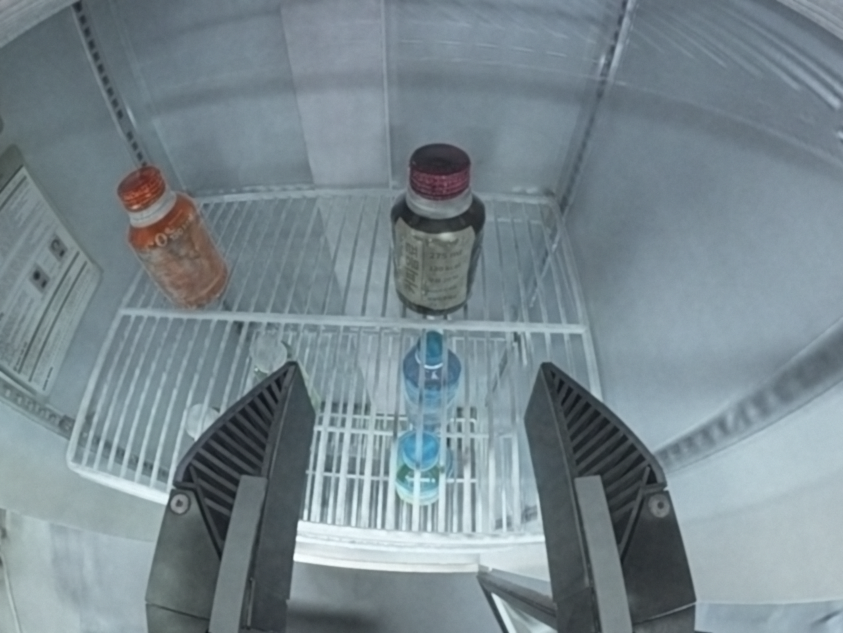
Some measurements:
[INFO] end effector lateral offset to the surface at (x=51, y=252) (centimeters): left by 31.4
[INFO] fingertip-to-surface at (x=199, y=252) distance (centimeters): 25.1
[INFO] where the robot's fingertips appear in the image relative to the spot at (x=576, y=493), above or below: above
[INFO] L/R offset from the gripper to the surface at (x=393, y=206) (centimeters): left by 1.8
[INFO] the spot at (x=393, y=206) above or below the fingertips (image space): above
